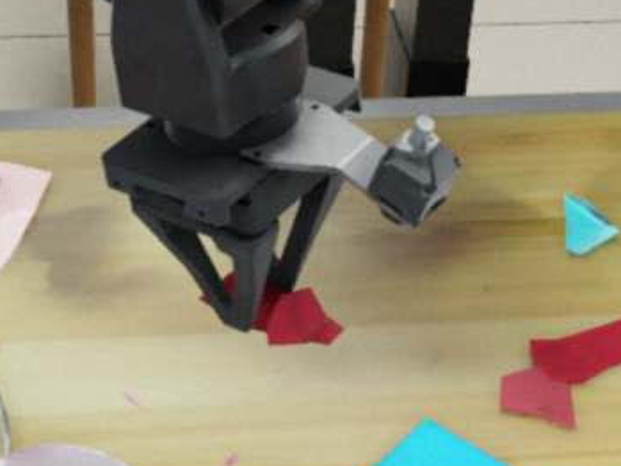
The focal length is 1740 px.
Q: Estimate the real-world distance between the red paper scrap located at (532, 385) and the spot at pixel (180, 64). (Unit: meters) A rough figure will do. Reply in plain English.
A: Looks like 0.32 meters.
Q: How far from the camera would you say the red paper scrap located at (532, 385) is (meters)? A rough figure will do. Reply in plain English.
A: The camera is 0.90 meters from the red paper scrap located at (532, 385).
Q: what is distance of the spot at pixel (214, 68) to the camera
(Unit: meters) A rough figure will do. Reply in plain English.
A: Looks like 0.66 meters.
Q: The spot at pixel (86, 111) or the spot at pixel (274, 123): which one is nearer the camera? Reply in plain English.
A: The closer one is the spot at pixel (274, 123).
Q: What's the distance from my viewpoint to the spot at pixel (63, 91) (meters)? A rough figure will do. Reply in plain English.
A: Depth: 2.33 meters.
Q: How far do you reckon the spot at pixel (193, 216) is from the spot at pixel (274, 123) (meters)? A rough figure will do. Reply in plain English.
A: roughly 0.05 meters
Q: Tell me how far into the scene the spot at pixel (193, 216) sits, measured from the camera. (Unit: meters) A rough figure will do. Reply in plain English.
A: That's 0.70 meters.
Q: How far away from the viewer does the spot at pixel (180, 64) sit (meters)? A rough figure will do. Reply in plain English.
A: I'd estimate 0.67 meters.
